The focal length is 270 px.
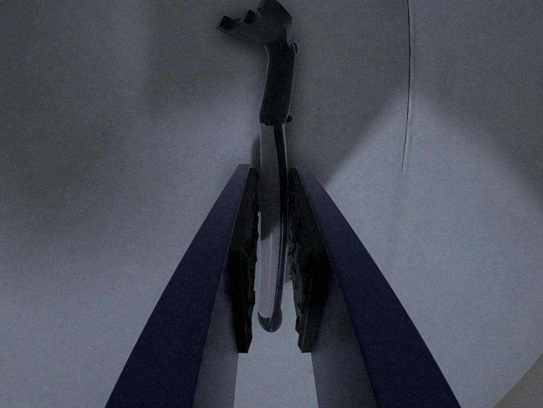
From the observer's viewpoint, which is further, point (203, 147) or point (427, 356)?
point (203, 147)

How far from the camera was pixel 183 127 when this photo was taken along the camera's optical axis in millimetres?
84

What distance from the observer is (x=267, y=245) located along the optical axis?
3.43 inches

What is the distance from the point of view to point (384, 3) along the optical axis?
8.8cm

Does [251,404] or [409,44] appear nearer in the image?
[409,44]

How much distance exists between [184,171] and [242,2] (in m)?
0.063

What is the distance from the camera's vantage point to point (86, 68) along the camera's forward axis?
0.066 meters

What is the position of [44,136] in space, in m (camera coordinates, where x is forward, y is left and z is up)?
(0.068, 0.078, 0.023)

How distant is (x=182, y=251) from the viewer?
0.100 metres

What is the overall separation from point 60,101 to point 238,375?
16.2cm

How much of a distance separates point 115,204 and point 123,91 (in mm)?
39

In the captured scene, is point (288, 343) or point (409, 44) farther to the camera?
point (288, 343)

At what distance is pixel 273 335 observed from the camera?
0.133m

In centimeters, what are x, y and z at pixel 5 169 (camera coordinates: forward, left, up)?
(6.5, 9.8, 1.3)

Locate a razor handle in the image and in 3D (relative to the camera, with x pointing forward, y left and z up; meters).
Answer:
(274, 207), at (0.082, -0.001, -0.001)

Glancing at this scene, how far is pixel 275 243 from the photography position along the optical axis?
8.6cm

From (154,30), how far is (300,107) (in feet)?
0.190

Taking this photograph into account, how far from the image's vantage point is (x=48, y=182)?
0.074 m
